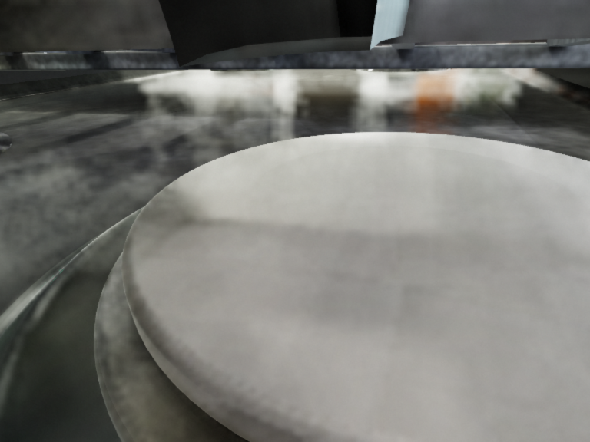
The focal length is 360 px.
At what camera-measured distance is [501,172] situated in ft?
0.21

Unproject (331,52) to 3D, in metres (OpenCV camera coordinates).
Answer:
(0.017, -0.079, 0.167)

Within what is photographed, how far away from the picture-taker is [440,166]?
0.07 metres

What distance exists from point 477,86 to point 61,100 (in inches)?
13.53

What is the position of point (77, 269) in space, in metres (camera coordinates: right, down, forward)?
(-0.037, 0.008, 0.063)

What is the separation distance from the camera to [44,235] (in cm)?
9.1

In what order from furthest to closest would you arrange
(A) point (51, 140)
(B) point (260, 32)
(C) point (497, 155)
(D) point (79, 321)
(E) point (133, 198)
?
(A) point (51, 140), (E) point (133, 198), (C) point (497, 155), (D) point (79, 321), (B) point (260, 32)

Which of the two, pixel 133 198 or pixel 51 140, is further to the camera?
pixel 51 140

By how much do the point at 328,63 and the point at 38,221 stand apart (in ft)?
0.44

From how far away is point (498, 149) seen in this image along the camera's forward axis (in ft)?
0.26

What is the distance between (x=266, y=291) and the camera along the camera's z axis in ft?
0.12

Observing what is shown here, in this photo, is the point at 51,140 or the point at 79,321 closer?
the point at 79,321

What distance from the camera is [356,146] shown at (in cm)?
8.3

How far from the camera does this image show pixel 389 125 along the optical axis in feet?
0.59

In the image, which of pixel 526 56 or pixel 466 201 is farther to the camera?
pixel 526 56

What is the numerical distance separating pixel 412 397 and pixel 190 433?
2.0 cm

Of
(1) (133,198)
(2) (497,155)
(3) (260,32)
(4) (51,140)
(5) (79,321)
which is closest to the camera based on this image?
(3) (260,32)

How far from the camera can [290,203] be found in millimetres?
56

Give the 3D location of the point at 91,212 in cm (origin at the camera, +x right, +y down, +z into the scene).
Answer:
(-5.6, -0.2, 10.1)

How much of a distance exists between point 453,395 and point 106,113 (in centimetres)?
26.7

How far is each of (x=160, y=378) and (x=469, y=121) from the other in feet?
0.62

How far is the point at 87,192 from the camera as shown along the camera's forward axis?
0.379 feet
